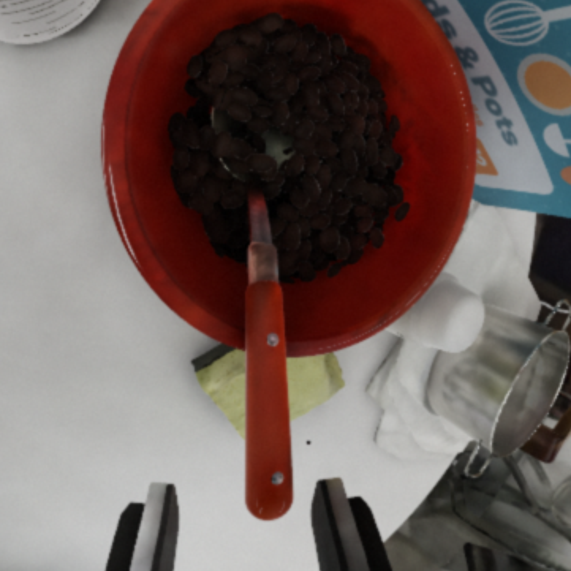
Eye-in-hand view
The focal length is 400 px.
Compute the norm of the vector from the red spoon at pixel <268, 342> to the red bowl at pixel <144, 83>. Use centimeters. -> They're about 9.7 cm apart.
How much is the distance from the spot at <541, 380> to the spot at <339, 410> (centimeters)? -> Close to 16.2 cm.
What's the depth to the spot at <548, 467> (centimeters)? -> 63.4 cm or so.
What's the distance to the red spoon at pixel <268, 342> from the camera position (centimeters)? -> Roughly 13.7 cm.
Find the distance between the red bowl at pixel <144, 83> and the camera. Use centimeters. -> It's about 11.5 cm away.
